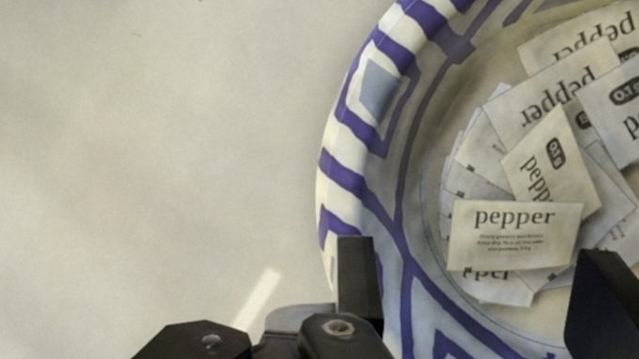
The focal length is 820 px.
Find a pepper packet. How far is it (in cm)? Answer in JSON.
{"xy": [522, 237], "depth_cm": 23.0}
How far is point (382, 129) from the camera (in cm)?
20.9
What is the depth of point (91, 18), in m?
0.240
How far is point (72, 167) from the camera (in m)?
0.250
